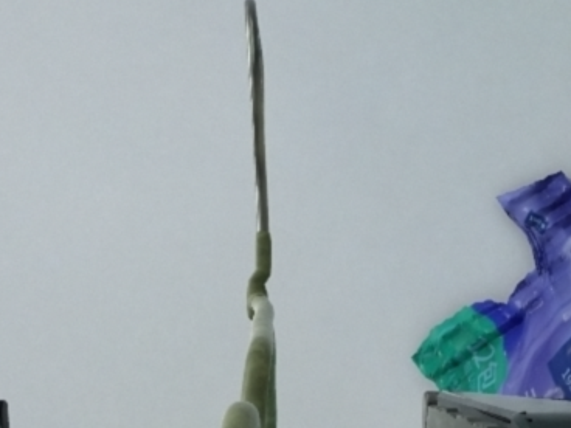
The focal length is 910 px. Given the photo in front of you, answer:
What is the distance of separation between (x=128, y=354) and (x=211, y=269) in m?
0.163

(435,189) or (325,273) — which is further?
(325,273)

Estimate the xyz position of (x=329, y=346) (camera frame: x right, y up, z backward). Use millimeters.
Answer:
(45, -136, -929)

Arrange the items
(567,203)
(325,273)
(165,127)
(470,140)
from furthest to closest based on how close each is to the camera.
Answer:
(165,127) > (325,273) > (470,140) > (567,203)

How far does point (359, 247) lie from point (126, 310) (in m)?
0.316

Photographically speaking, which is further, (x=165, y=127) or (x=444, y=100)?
(x=165, y=127)

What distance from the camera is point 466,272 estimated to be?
85.0 cm

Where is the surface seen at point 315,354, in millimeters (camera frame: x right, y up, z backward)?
(31, -146, -938)

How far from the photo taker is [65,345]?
1.118 metres

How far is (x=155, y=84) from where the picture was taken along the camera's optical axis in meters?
1.025

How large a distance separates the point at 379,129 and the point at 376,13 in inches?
4.43

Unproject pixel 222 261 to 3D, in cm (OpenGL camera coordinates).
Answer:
(-6.9, -5.2, -99.1)

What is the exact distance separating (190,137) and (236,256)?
14.3 centimetres

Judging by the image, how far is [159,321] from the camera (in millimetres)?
1041

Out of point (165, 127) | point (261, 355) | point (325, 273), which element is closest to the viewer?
point (261, 355)

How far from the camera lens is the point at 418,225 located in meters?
0.873

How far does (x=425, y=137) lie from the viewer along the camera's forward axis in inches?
34.02

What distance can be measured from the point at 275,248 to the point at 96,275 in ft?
0.834

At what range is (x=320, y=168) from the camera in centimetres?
92.4

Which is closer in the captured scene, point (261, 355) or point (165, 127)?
point (261, 355)

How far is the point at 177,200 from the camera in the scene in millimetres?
1018

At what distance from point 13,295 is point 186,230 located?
29.4 cm

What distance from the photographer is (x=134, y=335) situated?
1061 mm
